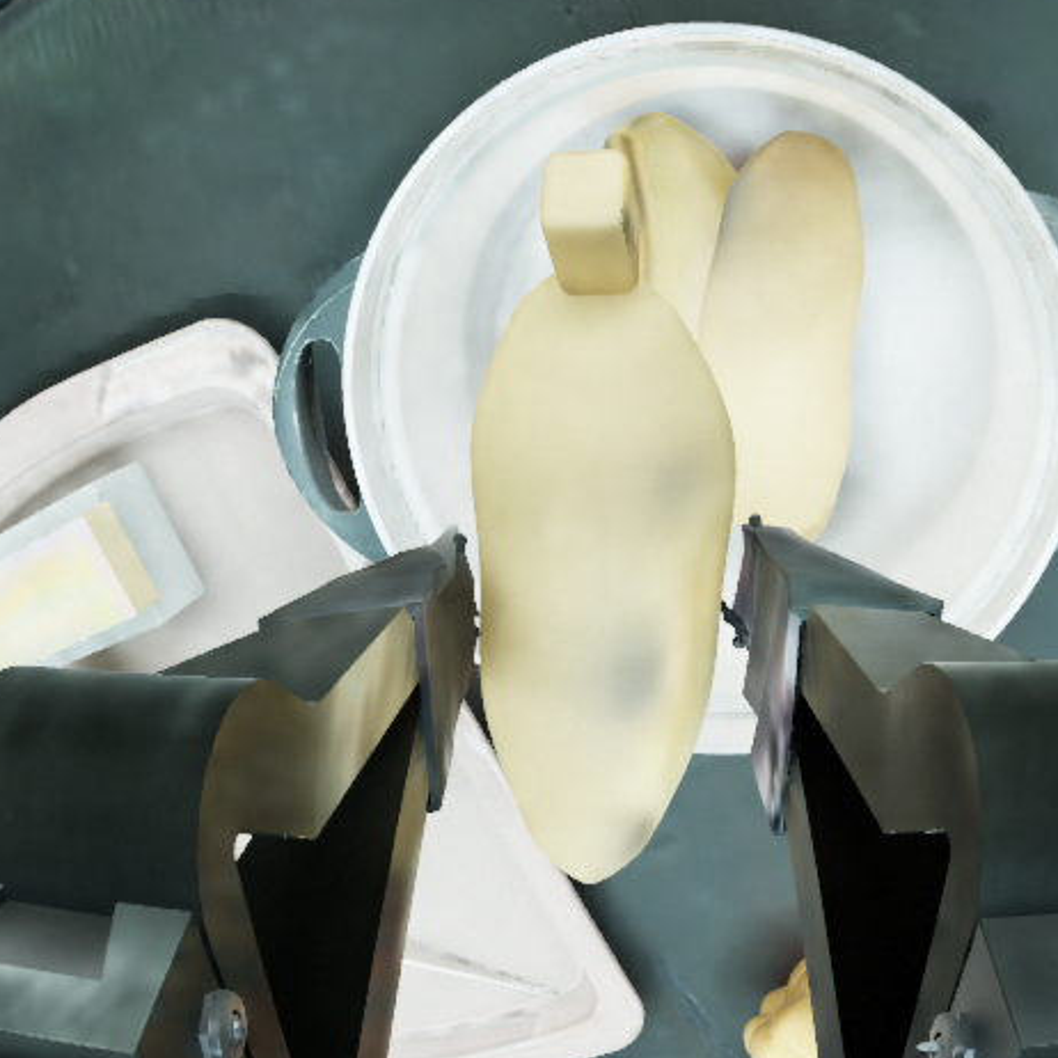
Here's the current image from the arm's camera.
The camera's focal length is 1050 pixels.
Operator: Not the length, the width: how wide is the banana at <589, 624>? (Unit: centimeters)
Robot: 2.9 centimeters
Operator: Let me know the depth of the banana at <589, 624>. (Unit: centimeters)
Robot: 11.5 centimeters
